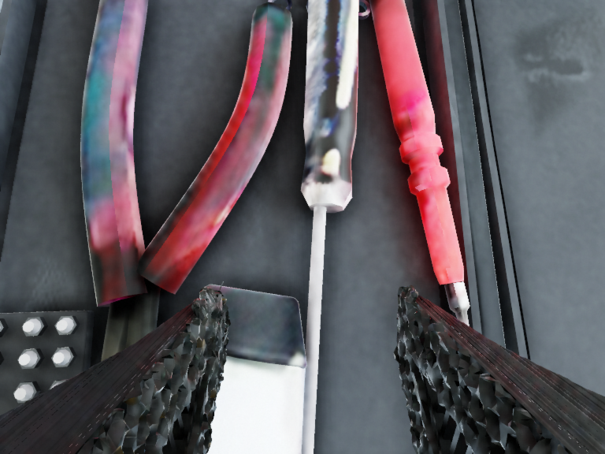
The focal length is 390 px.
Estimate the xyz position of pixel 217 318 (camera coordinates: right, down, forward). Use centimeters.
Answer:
(-2.1, 2.2, 9.7)

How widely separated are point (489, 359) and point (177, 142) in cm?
12.8

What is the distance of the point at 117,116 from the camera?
0.435 ft

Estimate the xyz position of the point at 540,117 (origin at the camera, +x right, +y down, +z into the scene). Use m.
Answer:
(0.104, -0.048, 0.173)

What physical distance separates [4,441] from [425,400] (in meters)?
0.073

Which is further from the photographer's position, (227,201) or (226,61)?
(226,61)

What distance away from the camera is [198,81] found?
0.516 feet

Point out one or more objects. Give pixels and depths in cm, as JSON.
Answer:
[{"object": "long nosed pliers", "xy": [119, 251], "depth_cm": 12.2}]

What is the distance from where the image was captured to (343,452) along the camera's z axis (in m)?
0.132

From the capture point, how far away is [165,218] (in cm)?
14.2

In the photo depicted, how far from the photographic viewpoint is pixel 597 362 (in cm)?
14.9

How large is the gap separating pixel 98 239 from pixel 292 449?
3.41 inches

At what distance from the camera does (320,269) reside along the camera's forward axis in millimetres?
135

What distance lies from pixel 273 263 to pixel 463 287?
6.7cm

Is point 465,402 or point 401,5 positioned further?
point 401,5

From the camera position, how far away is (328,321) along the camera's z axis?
14.2cm

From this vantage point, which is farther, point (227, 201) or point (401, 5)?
point (401, 5)

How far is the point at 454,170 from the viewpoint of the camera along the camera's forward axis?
0.500 feet
